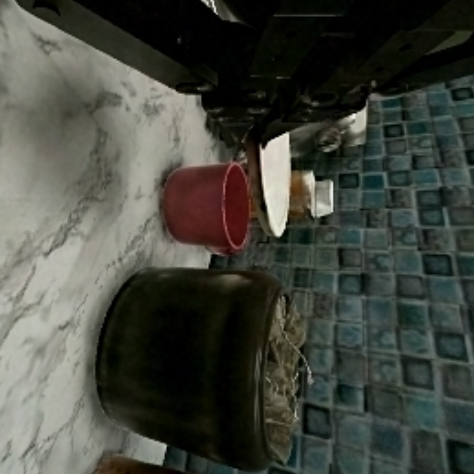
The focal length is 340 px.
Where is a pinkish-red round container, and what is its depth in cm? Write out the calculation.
Pixel: (207, 194)
Edges: (206, 165), (206, 250)
Size in the image = 250 - 165 = 85 px
Actual size ≈ 10.1 cm
Depth = focal length * actual size / size in the image = 340 * 10.1 / 85 = 40.4 cm
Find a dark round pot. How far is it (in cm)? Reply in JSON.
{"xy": [172, 319], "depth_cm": 27.8}
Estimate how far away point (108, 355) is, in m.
0.29
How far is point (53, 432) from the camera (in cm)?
25.8
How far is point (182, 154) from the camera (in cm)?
45.5
